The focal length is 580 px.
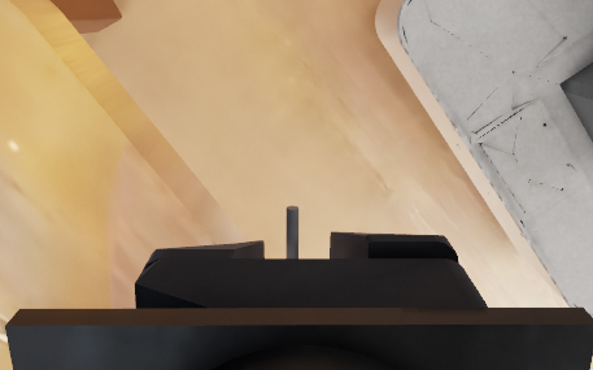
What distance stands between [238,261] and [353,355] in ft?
0.12

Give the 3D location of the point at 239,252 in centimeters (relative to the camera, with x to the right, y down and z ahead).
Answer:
(-1.4, 1.6, 13.7)

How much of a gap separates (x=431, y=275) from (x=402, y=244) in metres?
0.01

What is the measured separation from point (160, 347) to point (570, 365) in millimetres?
72

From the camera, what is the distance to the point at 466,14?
25.65 inches

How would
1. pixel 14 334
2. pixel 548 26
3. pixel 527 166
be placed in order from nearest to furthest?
pixel 14 334 < pixel 548 26 < pixel 527 166

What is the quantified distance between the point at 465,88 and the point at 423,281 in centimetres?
60.0

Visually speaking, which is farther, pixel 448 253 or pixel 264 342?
pixel 448 253

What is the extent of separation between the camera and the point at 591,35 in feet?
2.17

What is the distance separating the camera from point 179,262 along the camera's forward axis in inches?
4.86

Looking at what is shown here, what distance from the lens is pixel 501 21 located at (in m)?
0.65

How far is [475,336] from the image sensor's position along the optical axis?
100 mm

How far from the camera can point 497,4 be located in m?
0.65

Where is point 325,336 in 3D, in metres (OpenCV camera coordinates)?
(0.005, 0.026, 0.100)

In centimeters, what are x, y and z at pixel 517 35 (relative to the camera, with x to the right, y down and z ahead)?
(24.8, -16.8, 65.8)

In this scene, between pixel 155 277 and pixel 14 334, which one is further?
pixel 155 277

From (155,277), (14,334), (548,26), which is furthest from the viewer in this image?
(548,26)

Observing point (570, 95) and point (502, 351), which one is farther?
point (570, 95)

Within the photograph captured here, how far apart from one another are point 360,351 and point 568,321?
3.7 cm

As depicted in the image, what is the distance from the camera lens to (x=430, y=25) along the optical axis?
656 millimetres

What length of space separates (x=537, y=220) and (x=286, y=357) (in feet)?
2.29

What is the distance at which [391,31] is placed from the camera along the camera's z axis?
2.302 feet

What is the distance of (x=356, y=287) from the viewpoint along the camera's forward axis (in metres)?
0.12
